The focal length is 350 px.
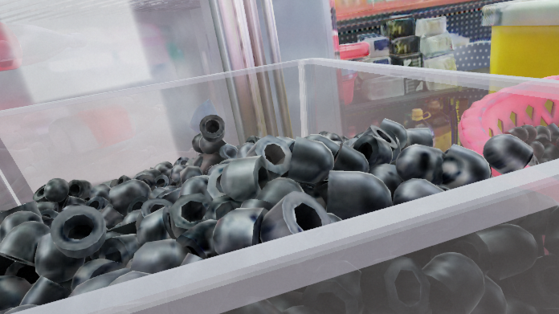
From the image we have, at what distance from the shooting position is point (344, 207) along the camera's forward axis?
0.307 ft

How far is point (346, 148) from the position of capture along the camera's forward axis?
0.12 m

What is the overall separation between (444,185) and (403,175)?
0.01 m

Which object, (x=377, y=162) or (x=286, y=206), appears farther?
(x=377, y=162)

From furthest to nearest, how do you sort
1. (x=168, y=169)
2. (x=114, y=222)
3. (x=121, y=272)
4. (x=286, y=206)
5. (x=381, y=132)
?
1. (x=168, y=169)
2. (x=114, y=222)
3. (x=381, y=132)
4. (x=121, y=272)
5. (x=286, y=206)

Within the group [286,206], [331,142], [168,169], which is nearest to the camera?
[286,206]

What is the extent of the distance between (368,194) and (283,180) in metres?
0.02

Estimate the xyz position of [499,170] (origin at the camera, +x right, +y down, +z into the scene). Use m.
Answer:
(0.079, 0.005, 0.124)

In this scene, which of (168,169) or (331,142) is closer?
(331,142)

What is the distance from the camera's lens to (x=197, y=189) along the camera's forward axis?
0.410 ft

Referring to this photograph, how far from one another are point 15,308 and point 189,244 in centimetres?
3.9

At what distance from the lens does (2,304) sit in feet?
0.36

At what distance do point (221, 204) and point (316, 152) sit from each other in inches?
1.22

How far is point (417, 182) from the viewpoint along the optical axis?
9.5 centimetres

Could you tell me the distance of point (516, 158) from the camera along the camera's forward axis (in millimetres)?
119

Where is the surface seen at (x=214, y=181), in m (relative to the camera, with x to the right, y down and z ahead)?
(-0.020, 0.008, 0.111)

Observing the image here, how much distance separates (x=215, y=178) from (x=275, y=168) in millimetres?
19

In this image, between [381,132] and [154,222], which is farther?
[381,132]

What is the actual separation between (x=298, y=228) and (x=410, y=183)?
4.2cm

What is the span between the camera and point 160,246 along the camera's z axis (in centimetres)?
8.9

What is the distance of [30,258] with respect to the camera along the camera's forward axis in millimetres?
113

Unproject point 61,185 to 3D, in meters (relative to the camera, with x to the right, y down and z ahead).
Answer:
(-0.139, 0.018, 0.232)

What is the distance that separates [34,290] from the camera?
10.1 centimetres
